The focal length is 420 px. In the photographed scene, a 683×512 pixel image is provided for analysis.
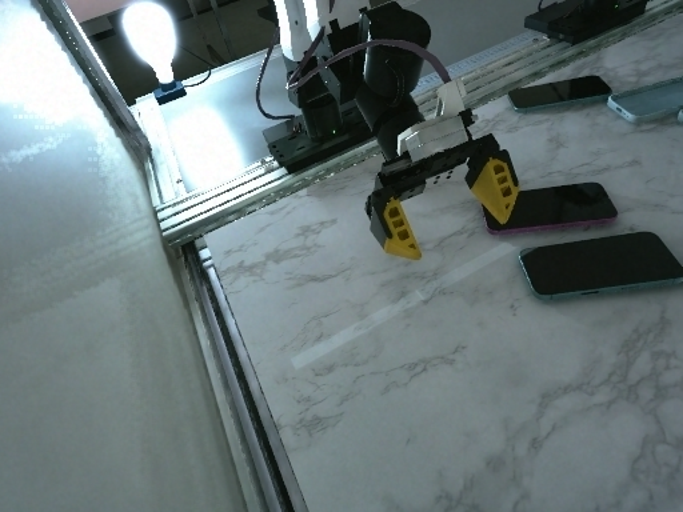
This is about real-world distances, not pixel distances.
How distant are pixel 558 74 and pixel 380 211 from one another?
568 millimetres

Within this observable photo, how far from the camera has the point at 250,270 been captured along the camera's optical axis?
56.2 centimetres

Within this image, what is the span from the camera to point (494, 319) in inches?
17.27

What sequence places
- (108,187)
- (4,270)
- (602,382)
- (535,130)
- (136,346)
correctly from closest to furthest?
(4,270) < (136,346) < (602,382) < (108,187) < (535,130)

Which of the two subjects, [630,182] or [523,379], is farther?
[630,182]

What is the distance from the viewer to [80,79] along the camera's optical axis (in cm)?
67.8

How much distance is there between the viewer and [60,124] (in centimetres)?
45.1

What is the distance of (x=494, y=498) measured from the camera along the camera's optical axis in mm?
331

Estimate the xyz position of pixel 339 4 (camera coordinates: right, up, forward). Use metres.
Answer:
(-0.002, 0.269, 0.447)

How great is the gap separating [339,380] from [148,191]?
561 mm

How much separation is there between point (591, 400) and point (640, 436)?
41 mm

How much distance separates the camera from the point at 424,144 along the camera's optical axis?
0.35 meters

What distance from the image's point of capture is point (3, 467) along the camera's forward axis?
0.16 meters

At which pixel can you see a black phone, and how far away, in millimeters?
(559, 207), 515 millimeters

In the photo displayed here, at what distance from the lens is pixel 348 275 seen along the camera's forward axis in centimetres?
52.1

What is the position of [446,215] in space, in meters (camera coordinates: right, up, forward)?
(0.140, 0.054, 0.559)

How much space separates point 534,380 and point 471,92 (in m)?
0.56

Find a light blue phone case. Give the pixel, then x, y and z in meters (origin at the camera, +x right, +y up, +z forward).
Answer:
(659,103), at (0.476, 0.229, 0.627)
